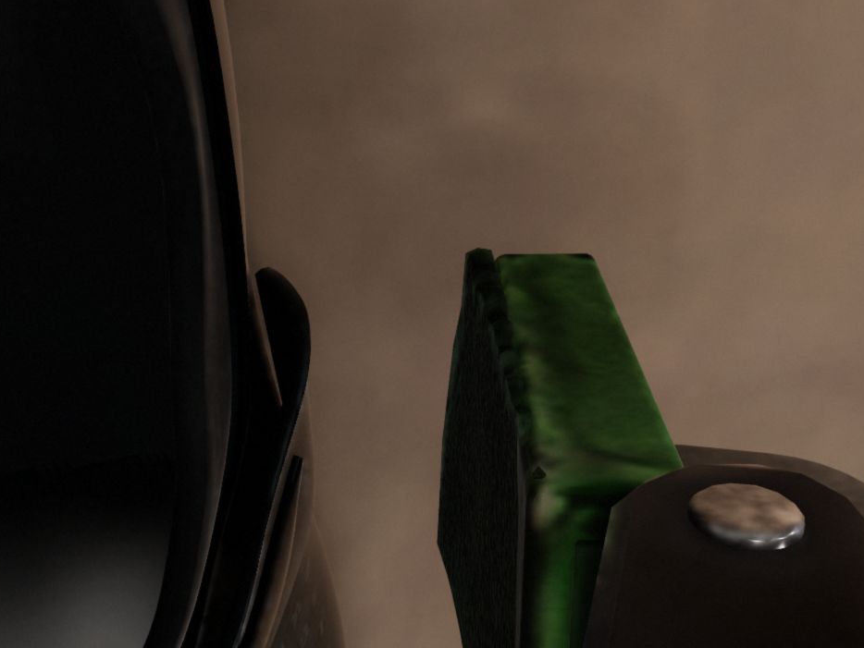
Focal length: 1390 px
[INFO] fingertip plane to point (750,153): 9.4cm
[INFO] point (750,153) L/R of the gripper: Right
